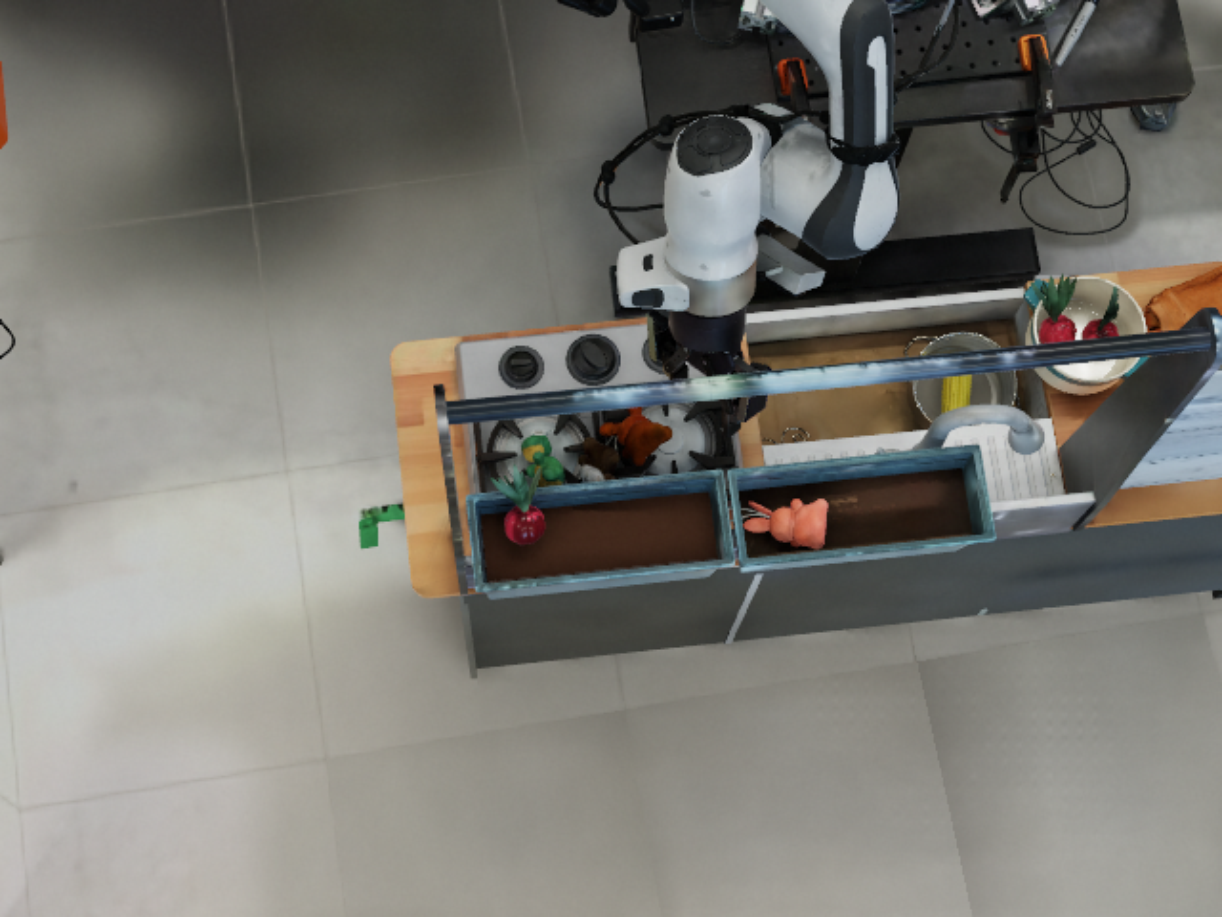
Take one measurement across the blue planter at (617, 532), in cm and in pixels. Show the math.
Physical span ≈ 26.1 cm
Edge pixels: (471, 547), (729, 521)
Apparent span = sqrt((729 - 471)^2 + (547 - 521)^2) = 259 px
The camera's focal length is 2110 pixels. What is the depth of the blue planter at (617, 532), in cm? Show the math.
Depth = focal length * physical span / apparent span = 2110 * 26.1 / 259 = 212.6 cm
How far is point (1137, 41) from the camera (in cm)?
232.7
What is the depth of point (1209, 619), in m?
2.882
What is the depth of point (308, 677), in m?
2.815
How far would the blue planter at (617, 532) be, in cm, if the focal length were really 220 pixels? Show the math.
Depth = focal length * physical span / apparent span = 220 * 26.1 / 259 = 22.2 cm
